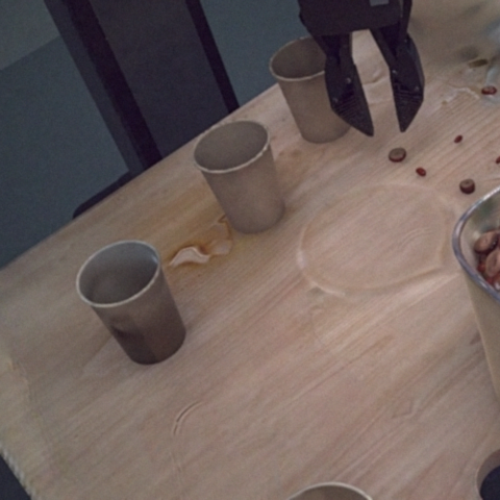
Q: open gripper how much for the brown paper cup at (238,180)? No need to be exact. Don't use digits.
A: six centimetres
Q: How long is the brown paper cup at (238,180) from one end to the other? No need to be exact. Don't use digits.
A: ten centimetres
